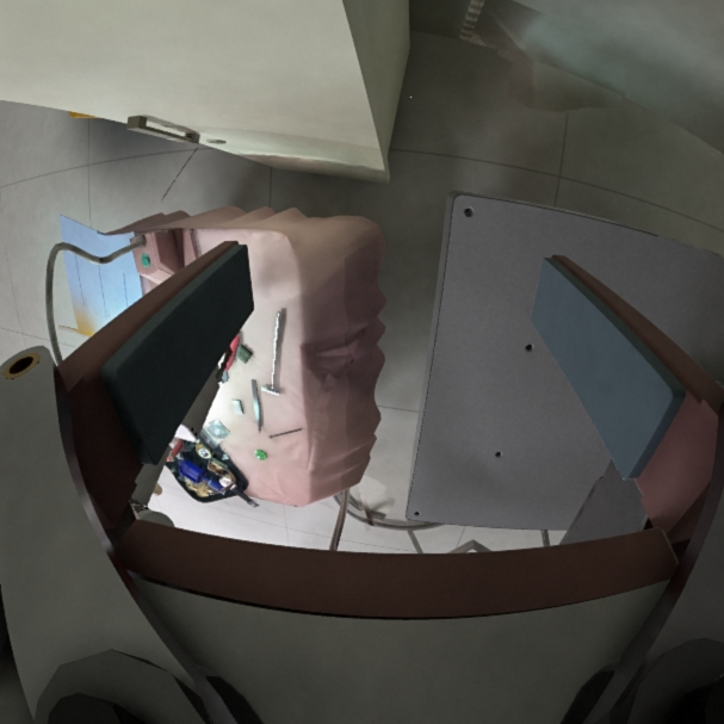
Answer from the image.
The lateral offset of the spot at pixel <456, 332> from the gripper fingertips is 9 centimetres right.
The lateral offset of the spot at pixel <478, 271> from the gripper fingertips is 11 centimetres right.
The lateral offset of the spot at pixel <470, 273> from the gripper fingertips is 10 centimetres right.
Relative to where the jaws point in the wrist view, the spot at pixel <478, 271> is 12 centimetres down.
Per the wrist feed, pointing the jaws at the spot at pixel <456, 332> needs a move down.
Along the gripper's pointing direction, the spot at pixel <456, 332> lies ahead of the fingertips by 32 centimetres.
